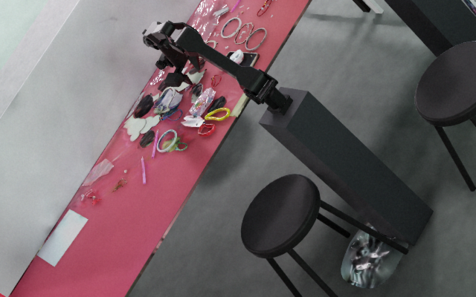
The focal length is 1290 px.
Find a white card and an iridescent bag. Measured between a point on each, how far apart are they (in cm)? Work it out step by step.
White card: pixel (66, 224), depth: about 445.7 cm
Iridescent bag: pixel (196, 108), depth: about 432.2 cm
Gap in the image plane: about 60.6 cm
Depth gap = 445.7 - 432.2 = 13.5 cm
Total distance = sqrt(gap in the image plane^2 + depth gap^2) = sqrt(60.6^2 + 13.5^2) = 62.1 cm
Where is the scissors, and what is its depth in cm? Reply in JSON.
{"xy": [195, 122], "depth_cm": 428.5}
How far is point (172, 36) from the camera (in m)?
4.68
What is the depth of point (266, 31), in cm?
432.5
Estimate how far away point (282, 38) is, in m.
4.24
